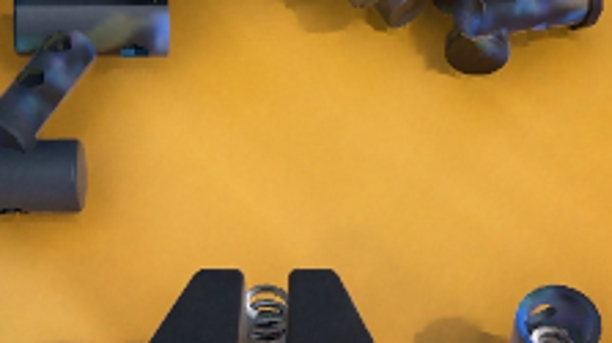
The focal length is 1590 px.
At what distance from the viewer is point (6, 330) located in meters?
0.17

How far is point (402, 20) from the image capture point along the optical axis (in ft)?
0.64

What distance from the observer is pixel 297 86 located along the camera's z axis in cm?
19.1

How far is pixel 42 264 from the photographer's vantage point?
0.586 feet

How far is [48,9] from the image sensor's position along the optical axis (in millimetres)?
185

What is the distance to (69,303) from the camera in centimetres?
17.6

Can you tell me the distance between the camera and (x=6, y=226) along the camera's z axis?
0.595 ft

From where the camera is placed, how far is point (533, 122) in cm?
18.8

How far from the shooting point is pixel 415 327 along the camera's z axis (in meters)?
0.17
